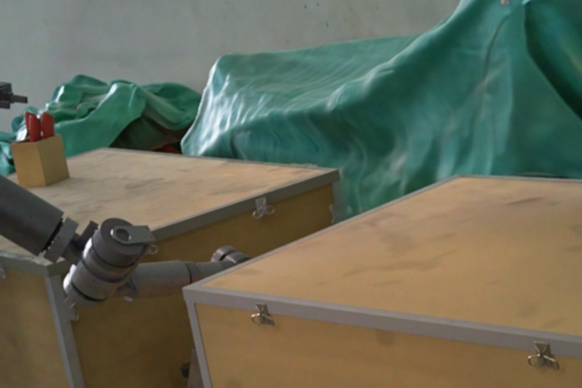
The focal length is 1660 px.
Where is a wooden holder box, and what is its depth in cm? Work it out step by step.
Location: (28, 162)
Edge pixels: (15, 167), (65, 156)
Span in the image = sqrt((65 - 15)^2 + (167 - 156)^2) = 51 px
Real span: about 11.2 cm
Distance from the camera = focal length * real span / span in the image = 1660 * 11.2 / 51 = 364.5 cm
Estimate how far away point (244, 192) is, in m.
3.222
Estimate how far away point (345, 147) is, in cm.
343.1
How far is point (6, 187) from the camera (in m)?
2.553
